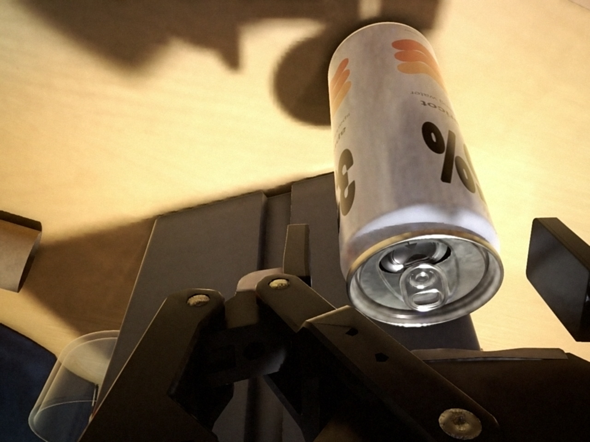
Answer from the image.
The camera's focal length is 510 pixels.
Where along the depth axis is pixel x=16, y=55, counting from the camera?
approximately 275 millimeters
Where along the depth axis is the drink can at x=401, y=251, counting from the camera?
approximately 179 millimeters
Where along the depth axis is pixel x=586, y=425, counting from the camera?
approximately 80 millimeters
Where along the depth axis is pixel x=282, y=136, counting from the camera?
approximately 314 millimeters
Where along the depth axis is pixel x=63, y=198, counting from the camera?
approximately 354 millimeters
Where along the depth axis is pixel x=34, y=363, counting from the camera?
approximately 493 millimeters
